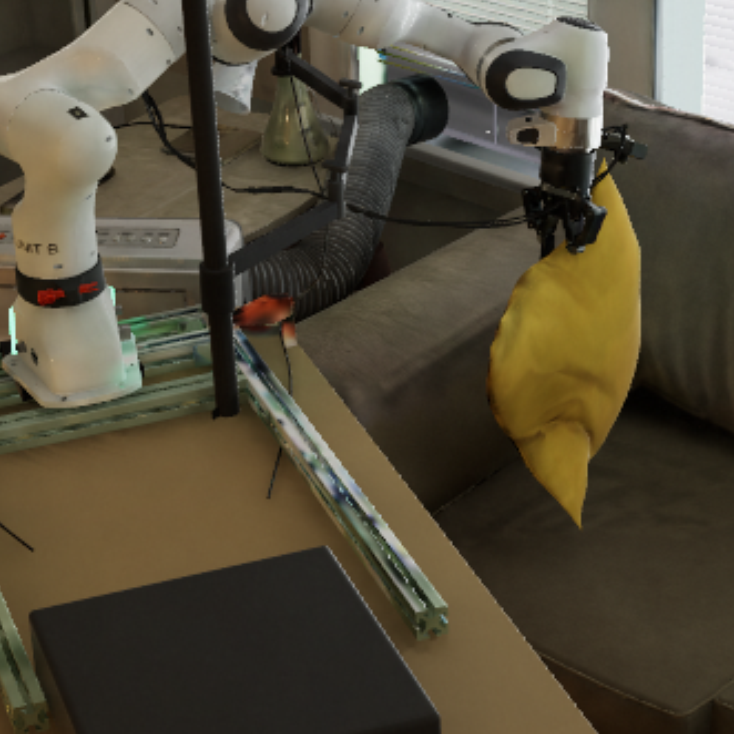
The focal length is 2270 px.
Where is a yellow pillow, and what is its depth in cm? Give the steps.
Position in the image: (566, 369)
Endpoints: (525, 463), (620, 195)
Span in the image = √((620 - 525)² + (463 - 195)²) = 284 px
Real span ≈ 41.6 cm
Depth = focal length × real span / span in the image = 2270 × 41.6 / 284 = 332.5 cm
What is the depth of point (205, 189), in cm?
289.1
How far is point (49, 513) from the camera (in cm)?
284.3
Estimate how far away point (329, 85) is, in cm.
337.0
